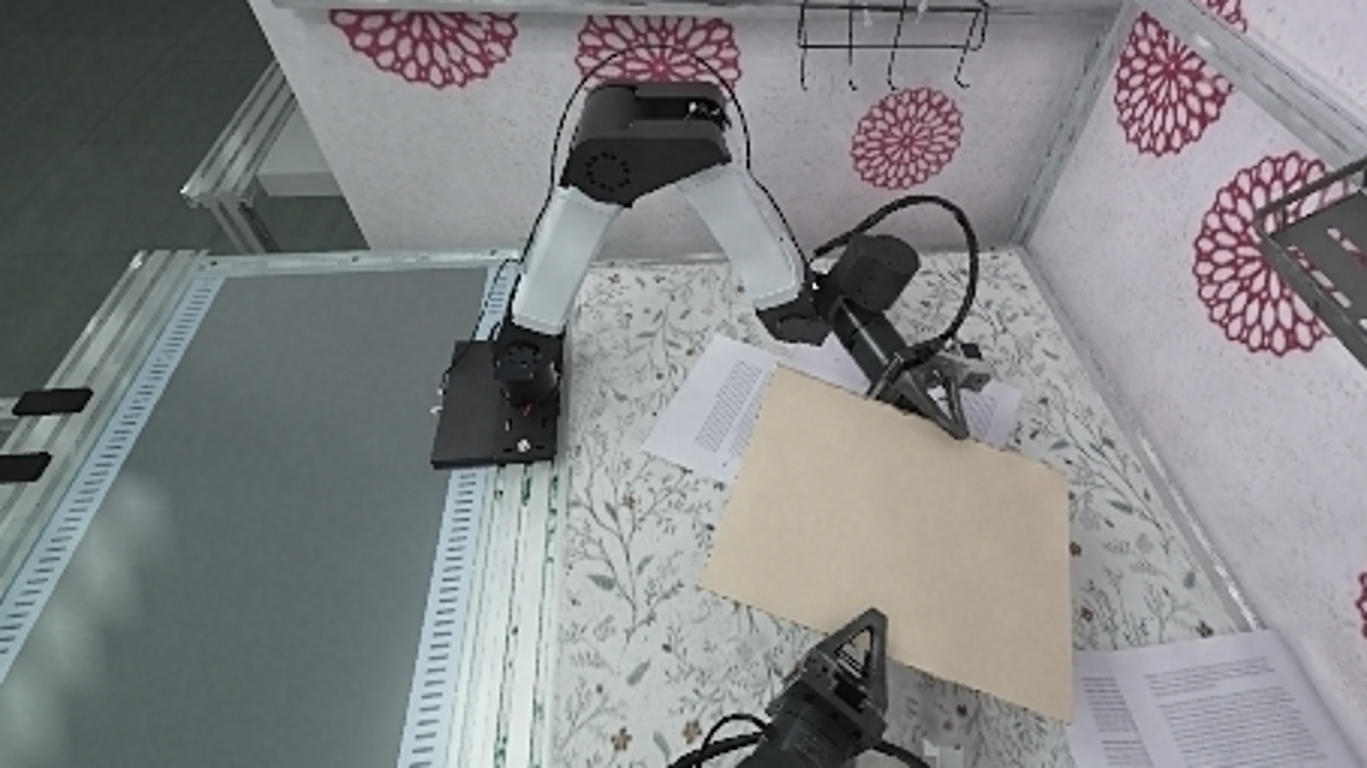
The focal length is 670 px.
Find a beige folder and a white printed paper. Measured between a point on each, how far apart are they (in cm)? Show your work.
Beige folder: at (889, 495), depth ~ 60.2 cm
White printed paper: at (1223, 721), depth ~ 64.7 cm
Gap in the image plane ~ 40.2 cm
Depth gap = 64.7 - 60.2 = 4.5 cm
Straight-line distance = sqrt(gap in the image plane**2 + depth gap**2) = sqrt(40.2**2 + 4.5**2) = 40.5 cm
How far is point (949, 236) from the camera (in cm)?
115.7
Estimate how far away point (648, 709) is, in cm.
61.8
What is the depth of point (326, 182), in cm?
111.7
